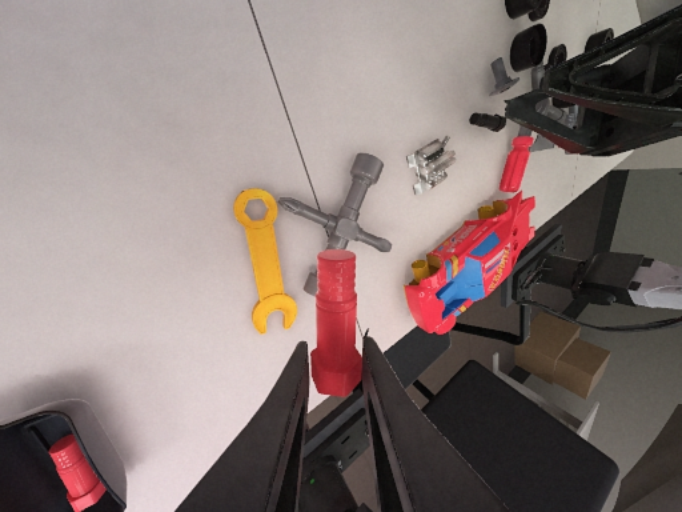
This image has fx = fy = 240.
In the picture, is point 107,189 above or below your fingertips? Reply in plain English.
Point 107,189 appears above the fingertips in the picture.
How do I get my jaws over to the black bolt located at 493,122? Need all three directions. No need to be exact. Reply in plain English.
Along the gripper's own axes, the black bolt located at 493,122 is offset from the fingertips by 21 cm right, 8 cm up and 28 cm forward.
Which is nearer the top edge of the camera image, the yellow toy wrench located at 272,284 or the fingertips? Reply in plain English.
The yellow toy wrench located at 272,284 is nearer the top of the camera image than the fingertips.
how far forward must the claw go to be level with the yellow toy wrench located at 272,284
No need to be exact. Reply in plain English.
The along-axis distance from the fingertips to the yellow toy wrench located at 272,284 works out to 11 cm.
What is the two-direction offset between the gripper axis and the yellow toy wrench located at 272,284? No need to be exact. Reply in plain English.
To center the yellow toy wrench located at 272,284 on the tool axis, the gripper moves 6 cm left and 5 cm down.
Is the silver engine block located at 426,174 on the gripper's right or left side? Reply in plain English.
To line up with the silver engine block located at 426,174, the gripper must shift right.
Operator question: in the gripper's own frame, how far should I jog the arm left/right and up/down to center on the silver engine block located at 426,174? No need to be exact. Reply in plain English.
To line the gripper up with the silver engine block located at 426,174 in its own frame, it should move 10 cm right and 3 cm up.
